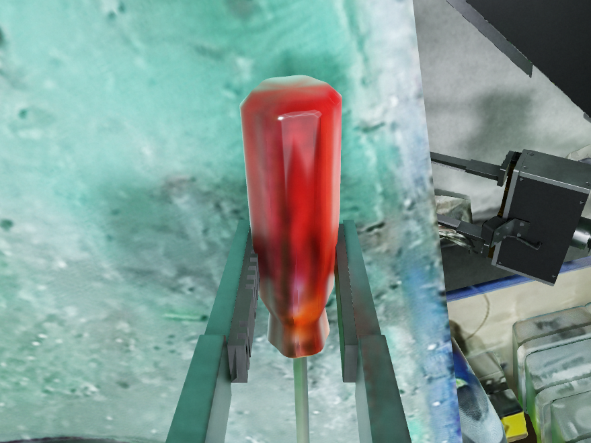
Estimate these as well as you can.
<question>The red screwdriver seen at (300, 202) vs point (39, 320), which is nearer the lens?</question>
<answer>the red screwdriver seen at (300, 202)</answer>
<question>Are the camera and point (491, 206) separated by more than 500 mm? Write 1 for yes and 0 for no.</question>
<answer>1</answer>
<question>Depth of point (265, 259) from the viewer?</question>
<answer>~144 mm</answer>
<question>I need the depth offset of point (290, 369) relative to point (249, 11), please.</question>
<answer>~91 mm</answer>
